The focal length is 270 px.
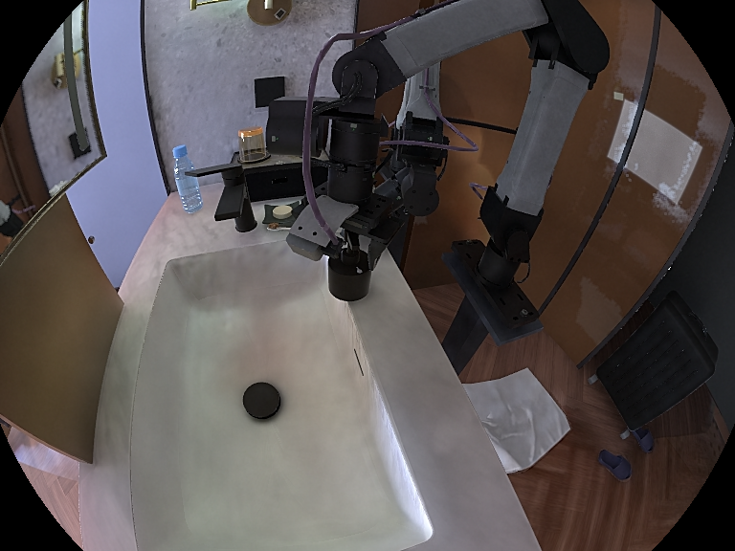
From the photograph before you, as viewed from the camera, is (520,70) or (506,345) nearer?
(520,70)

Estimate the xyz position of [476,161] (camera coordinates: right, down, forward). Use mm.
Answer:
(487, -513, 1086)

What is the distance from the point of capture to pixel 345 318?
449 mm

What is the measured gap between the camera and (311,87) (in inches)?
5.36

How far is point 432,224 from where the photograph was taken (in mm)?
1278

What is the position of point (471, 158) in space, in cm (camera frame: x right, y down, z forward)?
(45.8, -51.8, 107.0)

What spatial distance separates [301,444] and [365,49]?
521mm

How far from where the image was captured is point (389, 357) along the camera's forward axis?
0.358 meters

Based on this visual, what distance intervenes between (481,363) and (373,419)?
107.8cm

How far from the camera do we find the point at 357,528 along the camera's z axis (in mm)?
260

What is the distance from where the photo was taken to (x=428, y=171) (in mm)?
388

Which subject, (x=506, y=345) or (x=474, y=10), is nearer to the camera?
(x=474, y=10)

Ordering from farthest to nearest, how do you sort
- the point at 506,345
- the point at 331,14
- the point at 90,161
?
the point at 506,345
the point at 331,14
the point at 90,161

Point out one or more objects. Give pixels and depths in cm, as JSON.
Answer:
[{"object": "black suitcase", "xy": [654, 377], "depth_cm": 71.3}, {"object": "black faucet lever", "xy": [224, 169], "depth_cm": 39.7}, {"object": "black drain stopper", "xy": [259, 399], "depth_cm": 40.3}, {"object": "black wall panel", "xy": [264, 91], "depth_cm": 59.2}, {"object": "amber glass", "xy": [256, 149], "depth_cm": 60.4}]

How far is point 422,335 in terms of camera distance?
1.273 ft

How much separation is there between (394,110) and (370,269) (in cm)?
68.4

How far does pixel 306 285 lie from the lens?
0.590m

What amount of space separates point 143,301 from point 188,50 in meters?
0.648
